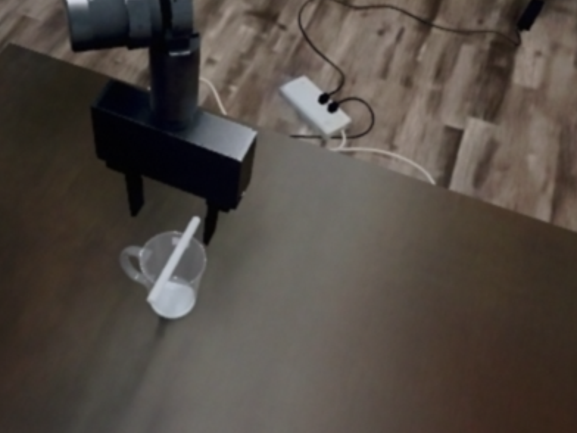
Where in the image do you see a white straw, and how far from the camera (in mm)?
[168,271], 890 mm

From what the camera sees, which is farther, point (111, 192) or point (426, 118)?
point (426, 118)

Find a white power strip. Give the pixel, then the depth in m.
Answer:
[296, 92], 2.317 m

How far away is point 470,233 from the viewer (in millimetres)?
1132

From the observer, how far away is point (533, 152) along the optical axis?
2345mm

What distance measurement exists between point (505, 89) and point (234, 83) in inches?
36.44

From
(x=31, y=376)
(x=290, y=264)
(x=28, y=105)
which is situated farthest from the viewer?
(x=28, y=105)

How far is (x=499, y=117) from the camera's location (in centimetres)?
241.9

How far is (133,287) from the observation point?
0.998m

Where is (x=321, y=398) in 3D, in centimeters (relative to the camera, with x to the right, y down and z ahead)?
(4.2, 23.4, 94.4)

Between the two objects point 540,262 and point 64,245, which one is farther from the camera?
point 540,262

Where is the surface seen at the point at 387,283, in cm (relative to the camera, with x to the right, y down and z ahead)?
(14.3, 9.7, 105.9)

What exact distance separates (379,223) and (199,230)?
0.901 feet

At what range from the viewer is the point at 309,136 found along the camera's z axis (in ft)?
7.380

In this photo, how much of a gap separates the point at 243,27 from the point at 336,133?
0.559 meters

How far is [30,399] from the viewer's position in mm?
889

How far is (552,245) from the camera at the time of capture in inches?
44.89

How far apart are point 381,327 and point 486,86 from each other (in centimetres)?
168.8

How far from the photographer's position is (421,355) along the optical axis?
0.999 m
